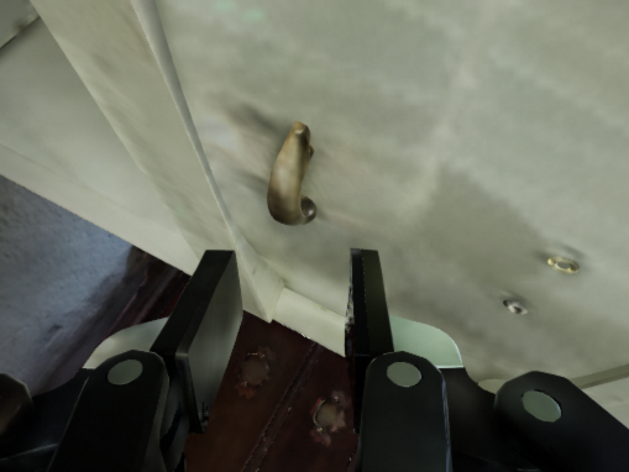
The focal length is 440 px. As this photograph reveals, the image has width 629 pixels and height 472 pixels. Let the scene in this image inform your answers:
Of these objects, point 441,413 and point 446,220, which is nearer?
point 441,413

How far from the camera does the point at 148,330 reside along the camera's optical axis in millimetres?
87

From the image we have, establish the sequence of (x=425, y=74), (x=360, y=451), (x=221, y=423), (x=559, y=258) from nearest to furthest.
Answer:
(x=360, y=451)
(x=425, y=74)
(x=559, y=258)
(x=221, y=423)

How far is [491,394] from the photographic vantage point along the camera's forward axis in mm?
71

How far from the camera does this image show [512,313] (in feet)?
0.47

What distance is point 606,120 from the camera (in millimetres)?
75

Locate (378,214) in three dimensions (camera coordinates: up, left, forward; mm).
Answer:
(7, -20, 133)

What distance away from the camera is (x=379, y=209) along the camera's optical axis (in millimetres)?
131

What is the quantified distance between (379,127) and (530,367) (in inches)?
5.18

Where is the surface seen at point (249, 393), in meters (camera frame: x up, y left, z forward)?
(-0.303, 0.125, 0.864)

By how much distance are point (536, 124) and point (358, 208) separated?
0.205 feet

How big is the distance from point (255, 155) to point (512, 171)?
78mm

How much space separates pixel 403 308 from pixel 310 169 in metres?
0.09

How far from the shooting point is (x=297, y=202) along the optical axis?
12.6cm

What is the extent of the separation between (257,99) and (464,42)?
0.06 m

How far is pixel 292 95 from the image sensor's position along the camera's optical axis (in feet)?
0.36

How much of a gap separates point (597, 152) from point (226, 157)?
0.357ft

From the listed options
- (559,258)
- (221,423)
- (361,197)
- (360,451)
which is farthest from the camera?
(221,423)

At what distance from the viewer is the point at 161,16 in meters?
0.11

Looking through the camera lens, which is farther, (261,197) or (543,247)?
(261,197)

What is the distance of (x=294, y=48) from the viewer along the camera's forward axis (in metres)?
0.10

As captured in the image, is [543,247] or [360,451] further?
[543,247]

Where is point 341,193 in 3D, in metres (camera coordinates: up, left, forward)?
(0.013, -0.008, 0.134)
